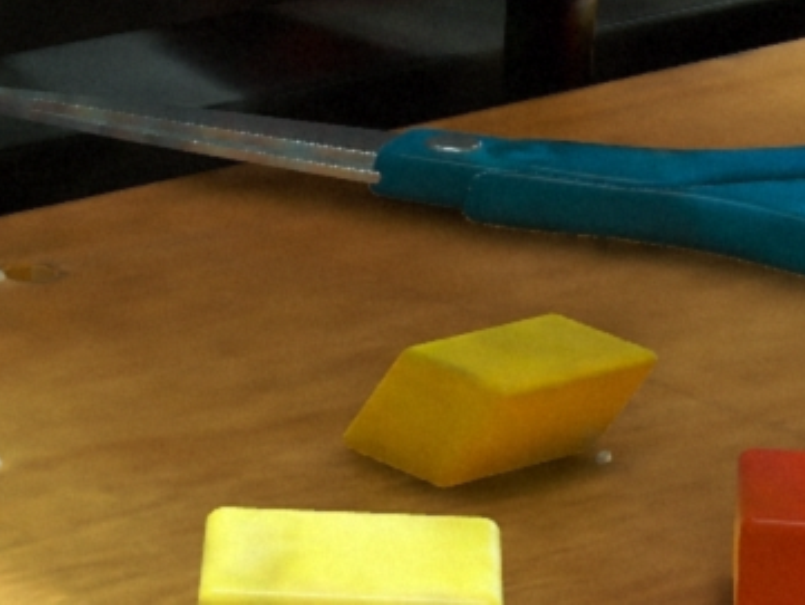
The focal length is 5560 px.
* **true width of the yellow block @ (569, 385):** 0.019 m.
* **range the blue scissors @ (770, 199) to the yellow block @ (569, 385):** 0.113 m.
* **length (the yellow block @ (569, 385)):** 0.043 m.
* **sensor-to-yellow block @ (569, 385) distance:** 0.729 m.
